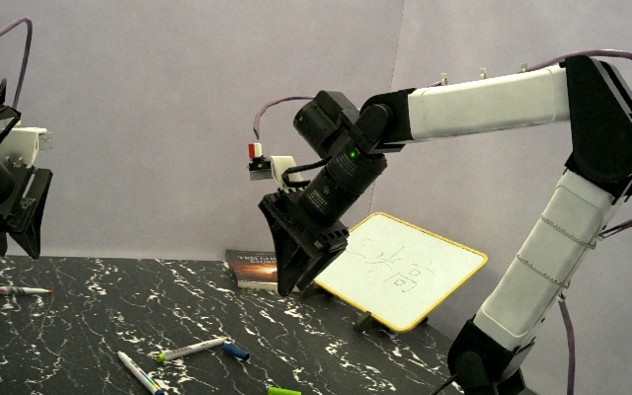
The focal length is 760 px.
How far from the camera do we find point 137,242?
144.6cm

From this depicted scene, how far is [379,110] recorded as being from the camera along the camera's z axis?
847 mm

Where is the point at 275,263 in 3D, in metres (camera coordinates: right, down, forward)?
(-0.080, 0.128, 1.479)

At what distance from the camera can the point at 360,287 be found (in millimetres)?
1313

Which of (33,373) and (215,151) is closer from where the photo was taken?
(33,373)

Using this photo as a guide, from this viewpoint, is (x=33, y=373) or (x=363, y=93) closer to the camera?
(x=33, y=373)

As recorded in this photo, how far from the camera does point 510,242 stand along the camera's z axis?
1286 mm

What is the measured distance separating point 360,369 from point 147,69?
67.6 cm

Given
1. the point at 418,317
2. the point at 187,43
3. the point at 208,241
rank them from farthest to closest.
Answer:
the point at 208,241
the point at 187,43
the point at 418,317

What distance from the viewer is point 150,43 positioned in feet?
4.509

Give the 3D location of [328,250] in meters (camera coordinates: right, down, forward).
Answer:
(0.015, 0.065, 0.934)

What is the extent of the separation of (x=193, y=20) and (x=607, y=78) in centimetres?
87.5

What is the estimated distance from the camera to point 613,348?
1.086 metres

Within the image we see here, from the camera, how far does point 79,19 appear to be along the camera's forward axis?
4.265 ft

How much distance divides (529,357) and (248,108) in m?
0.702

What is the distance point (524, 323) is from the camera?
0.785 meters

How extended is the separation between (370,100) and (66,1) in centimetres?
67.4
